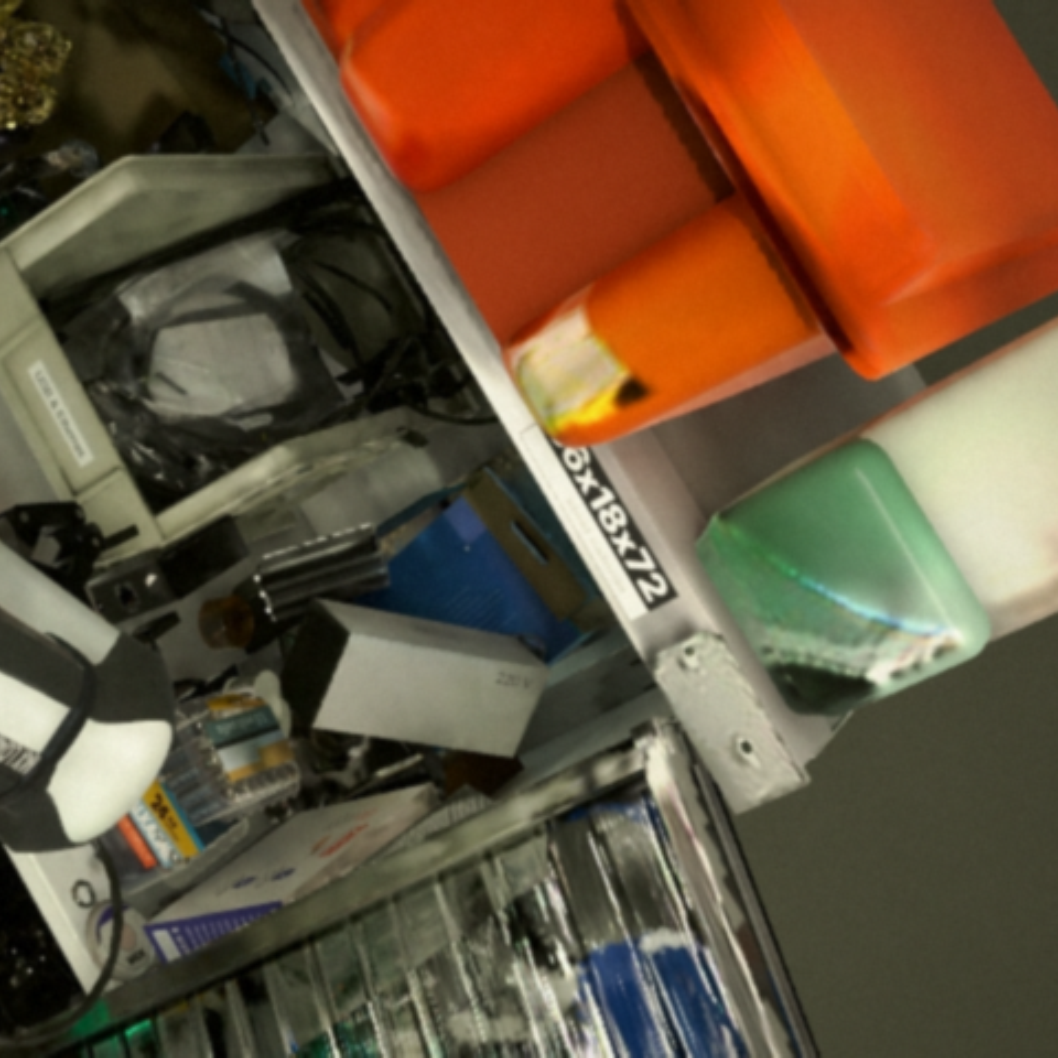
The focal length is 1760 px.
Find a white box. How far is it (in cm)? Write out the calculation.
Position in the image: (428, 660)
Edges: (286, 657), (535, 705)
Size in pixels = √((535 − 286)² + (705 − 657)²) = 254 px
True size ≈ 16.4 cm
Distance = focal length × true size ÷ size in pixels = 1760 × 16.4 ÷ 254 = 113.6 cm
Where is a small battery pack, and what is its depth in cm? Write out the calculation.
Position in the image: (243, 763)
Edges: (199, 697), (247, 815)
Size in pixels = √((247 − 199)² + (815 − 697)²) = 127 px
True size ≈ 7.1 cm
Distance = focal length × true size ÷ size in pixels = 1760 × 7.1 ÷ 127 = 98.4 cm
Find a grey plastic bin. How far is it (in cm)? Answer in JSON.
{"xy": [7, 336], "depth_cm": 105.9}
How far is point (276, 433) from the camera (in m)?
1.12
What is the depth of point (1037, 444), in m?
0.65
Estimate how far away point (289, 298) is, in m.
1.19
